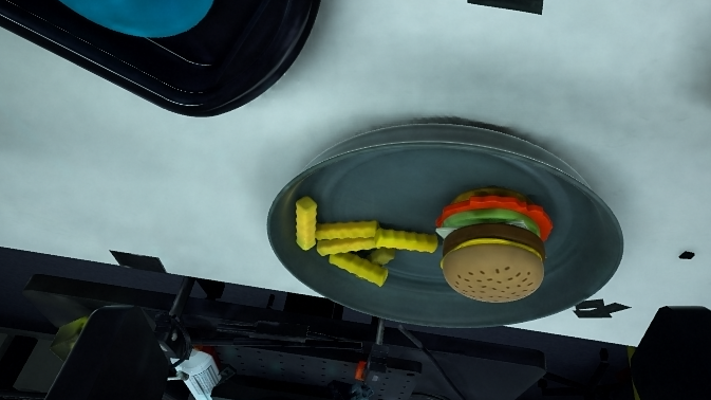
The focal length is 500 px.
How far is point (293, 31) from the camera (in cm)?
22.8
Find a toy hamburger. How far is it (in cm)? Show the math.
Location: (481, 244)
Edges: (494, 187), (494, 302)
Span in pixels = 302 − 187 = 115 px
Actual span ≈ 7.7 cm
Depth = focal length × actual span ÷ span in pixels = 500 × 7.7 ÷ 115 = 33.5 cm
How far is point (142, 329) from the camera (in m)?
0.082
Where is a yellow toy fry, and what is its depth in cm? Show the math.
Location: (410, 239)
Edges: (374, 236), (438, 244)
Span in pixels = √((438 − 374)² + (244 − 236)²) = 64 px
Actual span ≈ 5.1 cm
Depth = focal length × actual span ÷ span in pixels = 500 × 5.1 ÷ 64 = 39.8 cm
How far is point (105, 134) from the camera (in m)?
0.354
